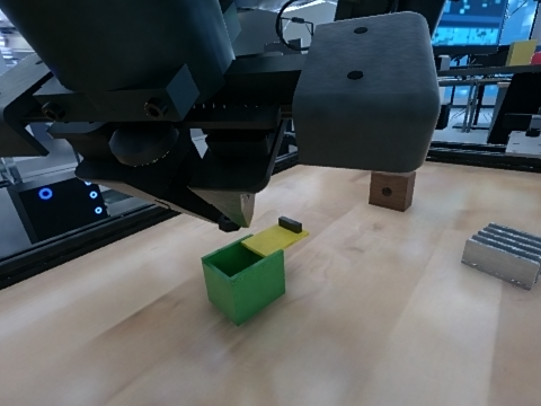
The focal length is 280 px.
Identify whichever of the point at x=251, y=397 and the heat sink at x=525, y=268 lies farther from the camera.
=> The heat sink at x=525, y=268
From this vantage point, how far off is the box at x=255, y=279?
=> 17.3 centimetres
What's the distance from my viewpoint to the point at x=236, y=124?
=> 9.1 centimetres
Which is nearest the camera out of the point at x=472, y=41 and the point at x=346, y=300?
=> The point at x=346, y=300
